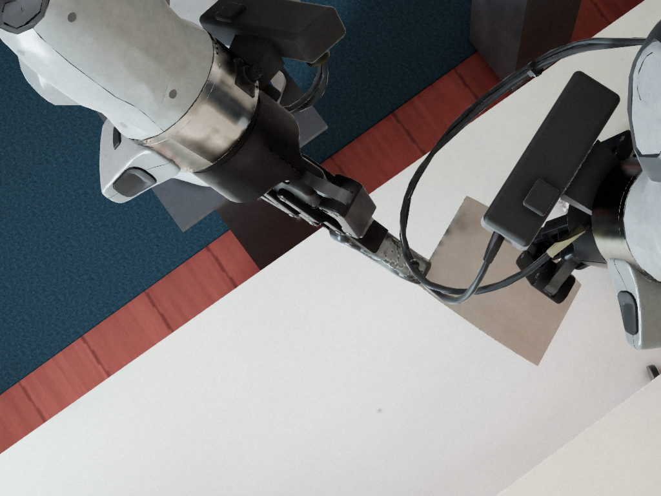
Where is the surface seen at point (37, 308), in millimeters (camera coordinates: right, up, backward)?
(-476, -98, -2431)

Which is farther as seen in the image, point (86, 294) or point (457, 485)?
point (86, 294)

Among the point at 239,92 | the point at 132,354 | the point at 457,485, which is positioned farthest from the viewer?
the point at 132,354

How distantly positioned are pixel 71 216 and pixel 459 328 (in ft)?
3.319

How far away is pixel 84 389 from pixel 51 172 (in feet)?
1.189

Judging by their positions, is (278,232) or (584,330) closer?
(584,330)

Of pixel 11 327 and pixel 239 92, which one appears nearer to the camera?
pixel 239 92

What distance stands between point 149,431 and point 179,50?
0.769 metres

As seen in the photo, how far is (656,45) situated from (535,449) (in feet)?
2.528

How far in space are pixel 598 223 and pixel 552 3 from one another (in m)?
1.149

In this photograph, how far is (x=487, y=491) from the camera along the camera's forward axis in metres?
1.595

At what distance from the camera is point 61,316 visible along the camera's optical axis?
7.959ft

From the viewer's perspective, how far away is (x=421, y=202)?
1656 mm

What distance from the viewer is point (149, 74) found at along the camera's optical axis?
3.052ft

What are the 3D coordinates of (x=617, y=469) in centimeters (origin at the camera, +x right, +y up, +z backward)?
(20.7, -15.9, -107.6)

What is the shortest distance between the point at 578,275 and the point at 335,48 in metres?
0.954

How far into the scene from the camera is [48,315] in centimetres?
242.8

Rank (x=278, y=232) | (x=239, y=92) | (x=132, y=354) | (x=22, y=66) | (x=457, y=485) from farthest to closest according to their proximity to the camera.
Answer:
(x=132, y=354), (x=278, y=232), (x=457, y=485), (x=22, y=66), (x=239, y=92)

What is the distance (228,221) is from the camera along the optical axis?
1.994 m

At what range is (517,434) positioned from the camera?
160.3cm

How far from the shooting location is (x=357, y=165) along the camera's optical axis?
2.445 metres

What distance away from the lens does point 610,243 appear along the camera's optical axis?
98.9cm

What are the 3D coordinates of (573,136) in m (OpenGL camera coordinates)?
(0.163, 0.074, -1.000)
